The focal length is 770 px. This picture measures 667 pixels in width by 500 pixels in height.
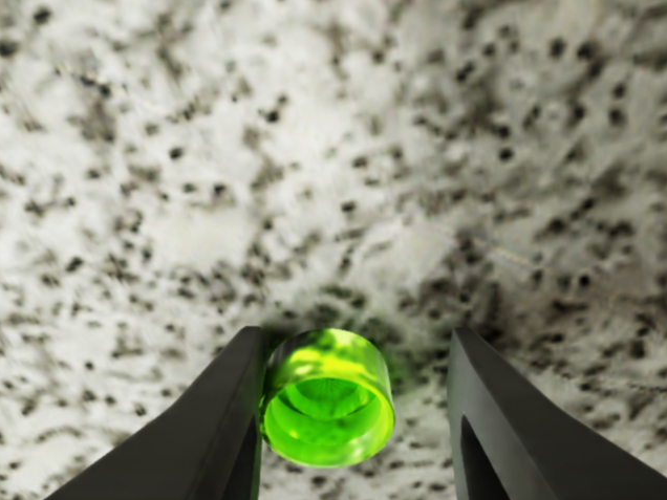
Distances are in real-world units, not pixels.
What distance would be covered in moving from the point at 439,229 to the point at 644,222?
1.23 inches

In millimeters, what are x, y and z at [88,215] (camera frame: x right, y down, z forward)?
(-37, -5, 117)

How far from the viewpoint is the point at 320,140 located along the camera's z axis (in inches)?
4.35

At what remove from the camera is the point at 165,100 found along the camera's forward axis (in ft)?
0.351

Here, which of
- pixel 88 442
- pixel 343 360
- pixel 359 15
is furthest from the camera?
pixel 88 442

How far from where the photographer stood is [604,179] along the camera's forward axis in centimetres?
11.4

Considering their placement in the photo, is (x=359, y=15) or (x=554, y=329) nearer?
(x=359, y=15)

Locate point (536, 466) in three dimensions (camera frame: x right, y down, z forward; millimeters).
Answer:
(21, 23, 81)

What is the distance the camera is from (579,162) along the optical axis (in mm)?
113

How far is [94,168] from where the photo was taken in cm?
11.3

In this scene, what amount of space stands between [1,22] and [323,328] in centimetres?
6.6

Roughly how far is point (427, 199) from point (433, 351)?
0.030 meters

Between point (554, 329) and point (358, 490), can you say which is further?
point (358, 490)

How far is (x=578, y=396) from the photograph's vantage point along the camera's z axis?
138 mm

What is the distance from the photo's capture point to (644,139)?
0.111m

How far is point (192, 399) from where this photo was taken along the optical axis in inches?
3.80
